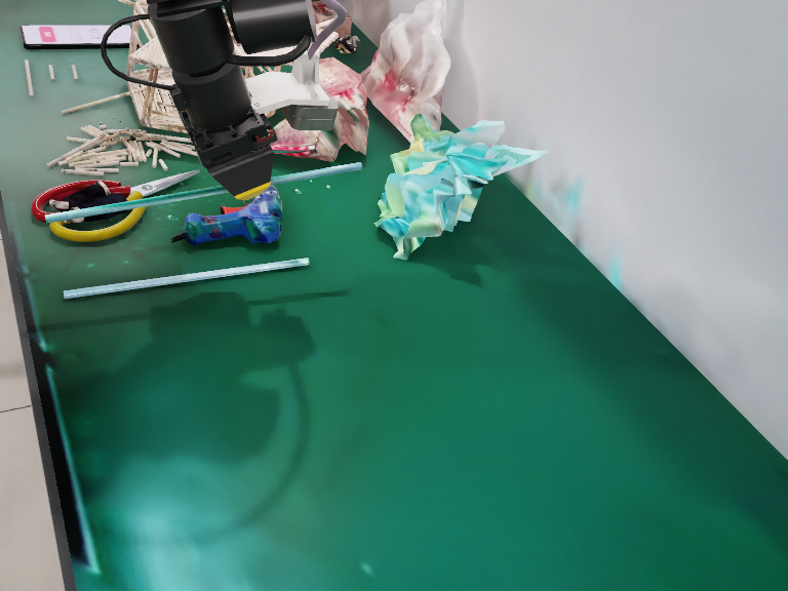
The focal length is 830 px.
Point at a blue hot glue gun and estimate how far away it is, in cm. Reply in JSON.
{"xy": [259, 225], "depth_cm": 88.8}
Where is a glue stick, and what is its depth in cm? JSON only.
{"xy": [100, 208], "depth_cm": 74.6}
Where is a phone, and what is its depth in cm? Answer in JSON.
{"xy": [57, 35], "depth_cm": 124.0}
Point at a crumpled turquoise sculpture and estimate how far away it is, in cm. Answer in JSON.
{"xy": [442, 174], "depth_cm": 94.0}
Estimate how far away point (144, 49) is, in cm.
99.5
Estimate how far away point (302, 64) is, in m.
0.750
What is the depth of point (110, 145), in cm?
102.0
